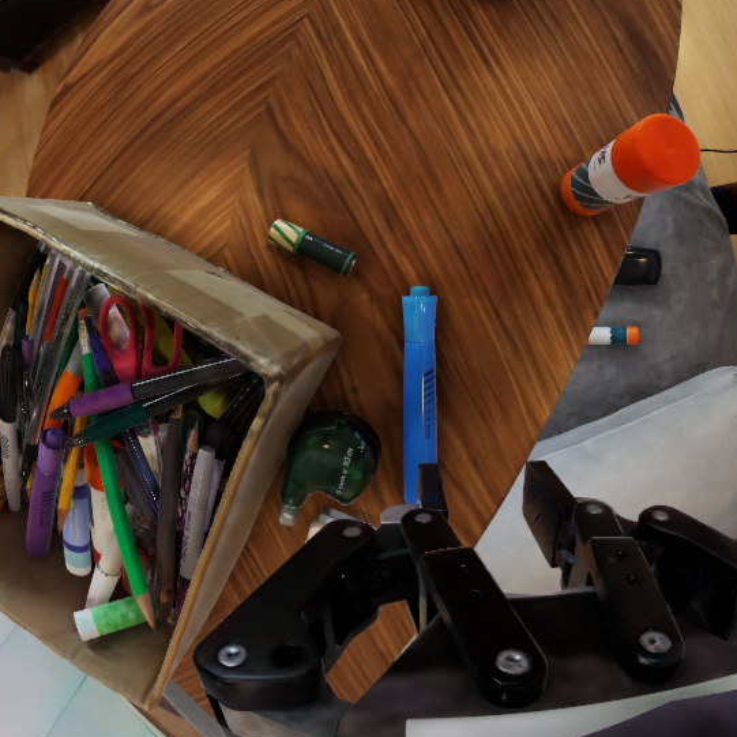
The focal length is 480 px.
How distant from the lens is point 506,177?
0.238 metres

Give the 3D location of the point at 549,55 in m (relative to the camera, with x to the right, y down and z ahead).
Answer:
(0.094, -0.181, 0.220)

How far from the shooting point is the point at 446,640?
0.249ft

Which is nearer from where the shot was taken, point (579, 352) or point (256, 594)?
point (256, 594)

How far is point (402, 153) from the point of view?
0.243 metres

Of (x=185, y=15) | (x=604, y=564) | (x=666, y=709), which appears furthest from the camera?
(x=185, y=15)

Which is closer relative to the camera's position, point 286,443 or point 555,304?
point 555,304

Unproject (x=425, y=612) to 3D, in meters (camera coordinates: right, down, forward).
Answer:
(0.011, 0.051, 0.092)

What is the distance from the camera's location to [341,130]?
0.245 m

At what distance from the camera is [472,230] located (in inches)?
9.69

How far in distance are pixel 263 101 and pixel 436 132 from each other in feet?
0.328

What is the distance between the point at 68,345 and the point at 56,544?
16.1cm

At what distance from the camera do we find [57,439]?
0.231m

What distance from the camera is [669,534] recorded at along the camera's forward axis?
0.101 m

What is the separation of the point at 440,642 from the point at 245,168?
25.7cm

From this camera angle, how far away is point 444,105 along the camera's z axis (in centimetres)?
23.5

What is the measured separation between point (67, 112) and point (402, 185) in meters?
0.244

